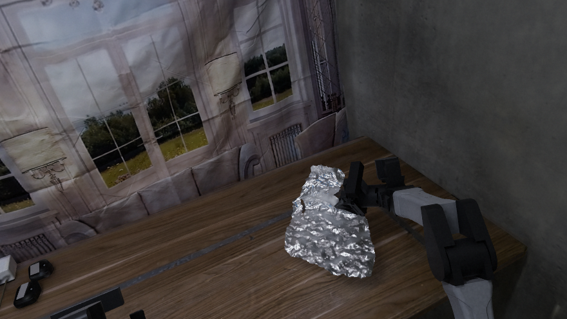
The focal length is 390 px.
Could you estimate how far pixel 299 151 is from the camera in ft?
5.110

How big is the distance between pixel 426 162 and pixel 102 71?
104.4 centimetres

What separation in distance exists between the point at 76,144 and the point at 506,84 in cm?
114.0

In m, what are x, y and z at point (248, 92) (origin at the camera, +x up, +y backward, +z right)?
(0.231, -1.333, -0.121)

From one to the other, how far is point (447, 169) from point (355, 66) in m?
0.543

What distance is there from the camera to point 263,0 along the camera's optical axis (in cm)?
121.5

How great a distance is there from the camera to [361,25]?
1421 mm

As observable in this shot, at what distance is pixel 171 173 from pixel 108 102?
342 millimetres

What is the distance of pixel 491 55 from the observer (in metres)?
0.982

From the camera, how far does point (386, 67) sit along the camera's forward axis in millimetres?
1370

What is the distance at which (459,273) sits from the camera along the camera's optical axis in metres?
0.632

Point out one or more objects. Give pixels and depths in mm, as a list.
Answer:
- silver aluminum foil [319, 231]: 1087 mm

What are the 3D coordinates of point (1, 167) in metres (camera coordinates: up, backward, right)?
(-0.021, -1.010, -0.737)

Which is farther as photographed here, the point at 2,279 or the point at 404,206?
the point at 2,279

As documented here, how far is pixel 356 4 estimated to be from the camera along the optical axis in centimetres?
140.4

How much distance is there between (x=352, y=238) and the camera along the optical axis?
3.465 ft

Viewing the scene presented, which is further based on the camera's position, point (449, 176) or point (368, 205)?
point (449, 176)

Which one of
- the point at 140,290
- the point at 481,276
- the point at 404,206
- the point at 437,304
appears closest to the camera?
the point at 481,276
